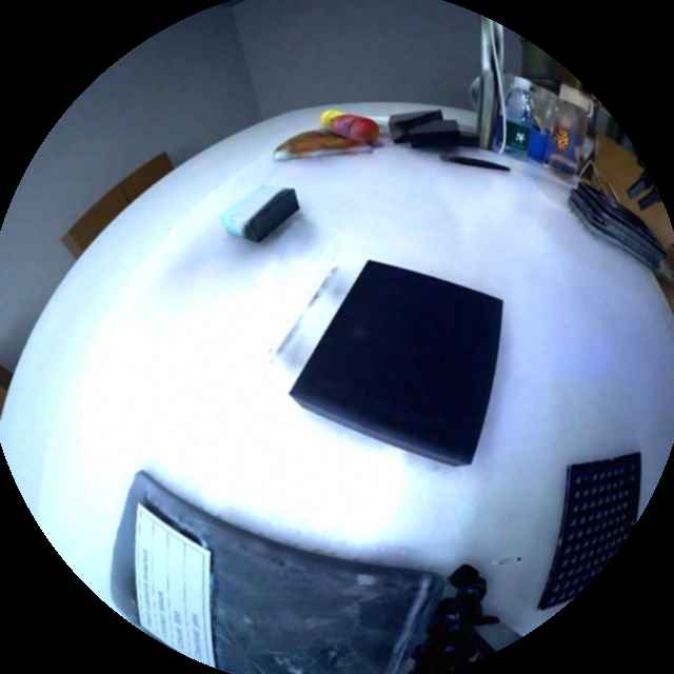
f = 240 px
### does the surface at <332, 597> sit closer to the lens than the small box at <242, 218> does
Answer in JSON.
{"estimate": true}

### How far off is the black grid tray at <573, 472> from whoever took this picture? Measure in millimeters. Answer in JSON.
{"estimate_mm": 64}

### Measure how far the clear bottle at <552, 164> and the black grid tray at <573, 472> are from each other. Measure in millimeters. Answer in JSON.
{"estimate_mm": 507}

### What's the camera-distance offset of the brown snack packet at <319, 141> beyond the black box at <432, 348>? Measure in millimeters. Answer in JSON.
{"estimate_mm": 203}

### Which is closest to the camera between the surface at <478, 163> and the surface at <108, 249>? Answer in JSON.
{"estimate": "surface at <478, 163>"}

### What is the distance between the camera and the clear bottle at <552, 164>? Measure in millimeters. Answer in JSON.
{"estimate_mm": 238}

